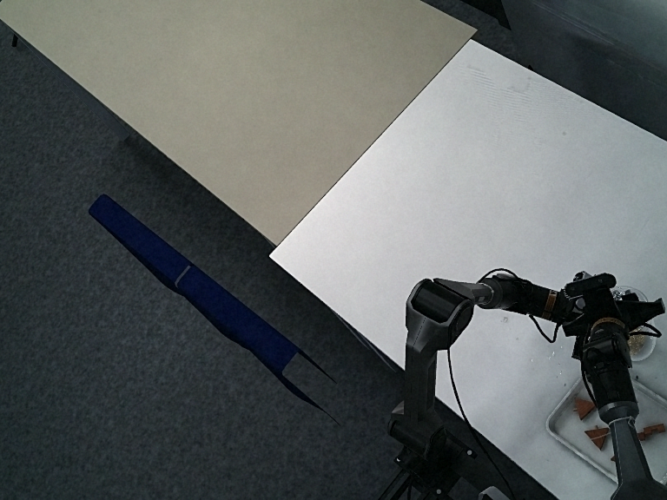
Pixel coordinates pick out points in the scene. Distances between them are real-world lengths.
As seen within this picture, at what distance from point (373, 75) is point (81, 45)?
3.249 feet

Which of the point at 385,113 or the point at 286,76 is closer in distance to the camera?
the point at 385,113

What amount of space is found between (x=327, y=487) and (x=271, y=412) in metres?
0.304

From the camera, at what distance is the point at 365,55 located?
2.463 metres

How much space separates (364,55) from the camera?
2.464 m

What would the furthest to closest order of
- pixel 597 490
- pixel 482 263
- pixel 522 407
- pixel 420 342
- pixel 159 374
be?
1. pixel 159 374
2. pixel 482 263
3. pixel 522 407
4. pixel 597 490
5. pixel 420 342

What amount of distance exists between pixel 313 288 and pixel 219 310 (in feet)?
0.763

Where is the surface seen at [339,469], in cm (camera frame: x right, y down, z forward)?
(1.6, 61.9, 277.7)

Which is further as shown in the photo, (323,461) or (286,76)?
(323,461)

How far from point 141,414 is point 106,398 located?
0.159 metres

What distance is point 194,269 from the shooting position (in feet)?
7.100

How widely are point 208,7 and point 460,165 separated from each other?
984 mm

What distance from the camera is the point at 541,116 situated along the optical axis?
2.186 m

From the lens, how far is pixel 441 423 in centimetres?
175.6

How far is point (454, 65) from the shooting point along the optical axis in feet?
7.683

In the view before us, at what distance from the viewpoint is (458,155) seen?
2220mm

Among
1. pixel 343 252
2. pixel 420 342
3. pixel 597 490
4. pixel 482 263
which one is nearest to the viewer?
pixel 420 342

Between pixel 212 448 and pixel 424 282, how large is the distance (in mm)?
1496

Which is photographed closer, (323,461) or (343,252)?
(343,252)

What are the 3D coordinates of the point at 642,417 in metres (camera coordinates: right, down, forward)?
(0.562, 0.306, 1.806)

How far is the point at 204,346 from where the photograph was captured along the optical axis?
3.139m

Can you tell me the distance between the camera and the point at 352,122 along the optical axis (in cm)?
238.0

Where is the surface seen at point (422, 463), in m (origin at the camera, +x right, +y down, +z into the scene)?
(0.164, 0.394, 1.813)
